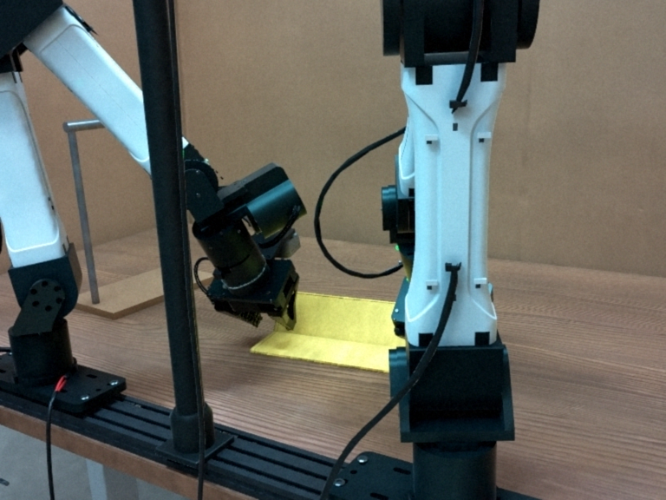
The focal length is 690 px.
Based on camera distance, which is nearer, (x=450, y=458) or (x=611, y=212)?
(x=450, y=458)

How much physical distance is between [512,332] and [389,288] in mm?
258

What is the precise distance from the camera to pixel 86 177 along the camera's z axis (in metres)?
1.480

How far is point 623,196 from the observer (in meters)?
1.145

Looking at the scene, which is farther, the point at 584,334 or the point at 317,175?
the point at 317,175

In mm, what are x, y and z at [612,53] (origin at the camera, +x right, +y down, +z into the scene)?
(449, -315, 1111)

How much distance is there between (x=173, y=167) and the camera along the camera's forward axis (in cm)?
57.5

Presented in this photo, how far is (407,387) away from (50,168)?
1.141 metres

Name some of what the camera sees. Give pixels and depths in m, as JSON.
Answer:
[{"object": "rack", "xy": [151, 290], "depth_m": 1.155}]

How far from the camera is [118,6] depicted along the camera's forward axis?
1.518 metres

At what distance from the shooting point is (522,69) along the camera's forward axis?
3.910 feet

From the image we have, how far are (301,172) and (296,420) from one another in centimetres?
82.2

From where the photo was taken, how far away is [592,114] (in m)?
1.146

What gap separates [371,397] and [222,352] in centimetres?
23.8

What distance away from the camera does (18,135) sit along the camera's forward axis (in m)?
0.707

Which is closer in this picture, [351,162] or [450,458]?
[450,458]

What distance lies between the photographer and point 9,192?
2.353ft

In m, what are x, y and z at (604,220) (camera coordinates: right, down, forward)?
(0.459, -0.050, 1.169)
